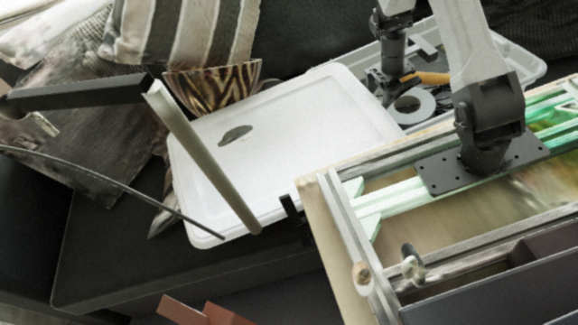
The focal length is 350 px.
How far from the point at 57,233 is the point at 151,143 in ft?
1.36

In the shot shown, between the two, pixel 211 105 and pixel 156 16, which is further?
pixel 211 105

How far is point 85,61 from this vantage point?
988mm

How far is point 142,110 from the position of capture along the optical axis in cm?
108.2

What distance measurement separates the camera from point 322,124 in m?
0.93

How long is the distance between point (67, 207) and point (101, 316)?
402 millimetres

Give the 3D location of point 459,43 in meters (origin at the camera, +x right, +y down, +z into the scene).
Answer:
(0.237, -0.165, 0.481)

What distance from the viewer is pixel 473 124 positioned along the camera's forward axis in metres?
0.49

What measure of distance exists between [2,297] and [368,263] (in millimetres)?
1013

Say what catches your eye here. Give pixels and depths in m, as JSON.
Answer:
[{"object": "patterned bowl", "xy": [192, 89], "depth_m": 0.980}]

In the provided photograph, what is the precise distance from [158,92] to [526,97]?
62.7 cm

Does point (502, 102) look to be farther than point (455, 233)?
No

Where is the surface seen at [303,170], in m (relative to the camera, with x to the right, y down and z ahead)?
(0.037, 0.019, 0.849)

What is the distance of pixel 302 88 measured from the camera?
39.95 inches

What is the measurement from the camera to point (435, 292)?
51.4 cm

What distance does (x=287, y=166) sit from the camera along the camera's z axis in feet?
2.85

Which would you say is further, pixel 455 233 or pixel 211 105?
pixel 211 105

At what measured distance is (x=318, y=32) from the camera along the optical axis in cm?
112.7
